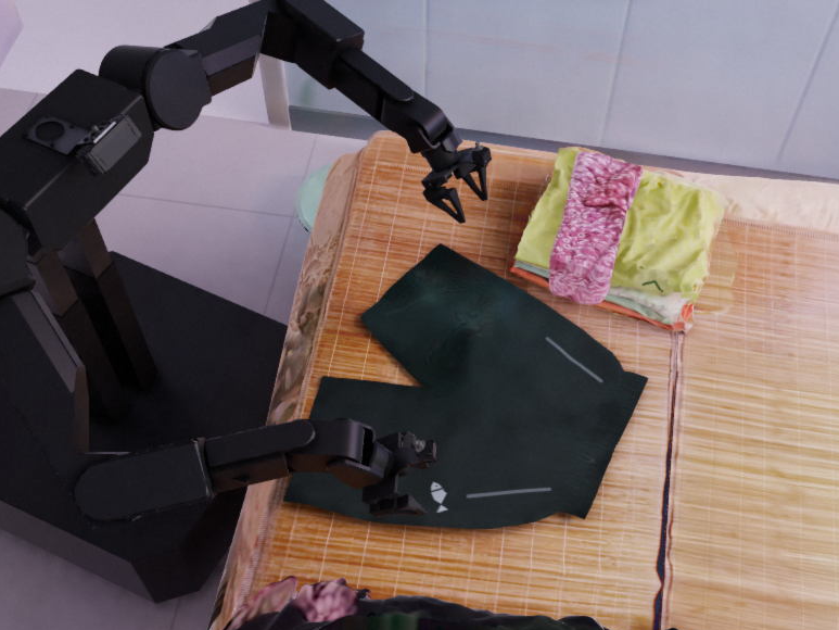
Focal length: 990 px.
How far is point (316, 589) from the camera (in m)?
1.275
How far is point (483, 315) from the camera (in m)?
1.889
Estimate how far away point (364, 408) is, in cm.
175.4
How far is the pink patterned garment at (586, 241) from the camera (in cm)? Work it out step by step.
Real size ≈ 29.7 cm
Endpoints: (570, 299), (611, 157)
Size in the image = √((611 - 570)² + (299 - 157)²) = 148 px
Depth = focal length · real size / size in the image = 990 · 29.7 / 148 = 198.7 cm
